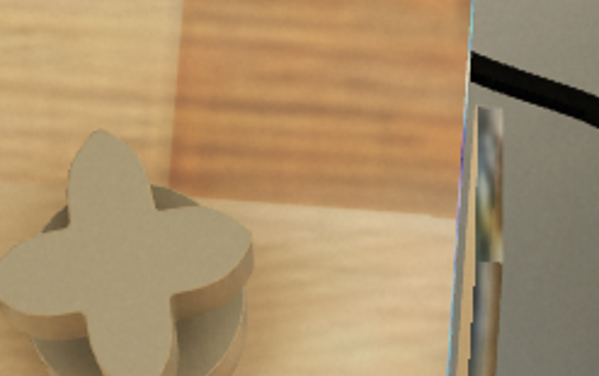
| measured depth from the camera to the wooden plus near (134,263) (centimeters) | 44 |
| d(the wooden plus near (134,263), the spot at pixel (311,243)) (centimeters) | 6 |
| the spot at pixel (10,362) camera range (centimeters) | 50 |
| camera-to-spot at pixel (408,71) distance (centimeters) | 50 |
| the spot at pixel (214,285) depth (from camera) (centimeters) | 44 |
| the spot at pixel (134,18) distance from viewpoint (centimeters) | 50 |
